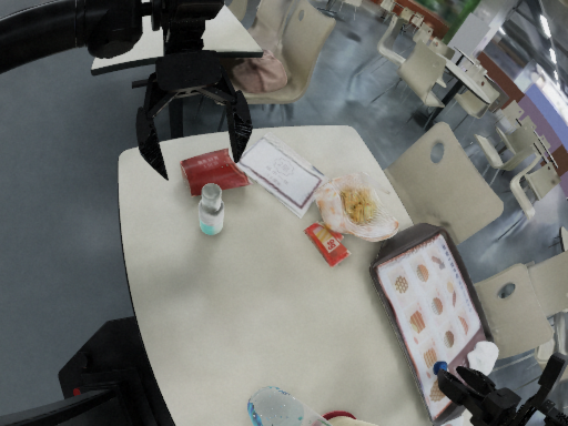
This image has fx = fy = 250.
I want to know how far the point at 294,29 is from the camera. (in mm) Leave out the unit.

1060

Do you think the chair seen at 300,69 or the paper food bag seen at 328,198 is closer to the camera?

paper food bag

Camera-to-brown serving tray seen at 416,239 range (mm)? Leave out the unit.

489

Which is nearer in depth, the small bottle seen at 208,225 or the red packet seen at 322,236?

small bottle

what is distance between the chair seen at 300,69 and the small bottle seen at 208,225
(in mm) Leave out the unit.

1083

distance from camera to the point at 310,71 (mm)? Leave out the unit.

1049

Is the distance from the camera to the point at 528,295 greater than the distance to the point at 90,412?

yes

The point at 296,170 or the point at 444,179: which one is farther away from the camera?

point at 444,179

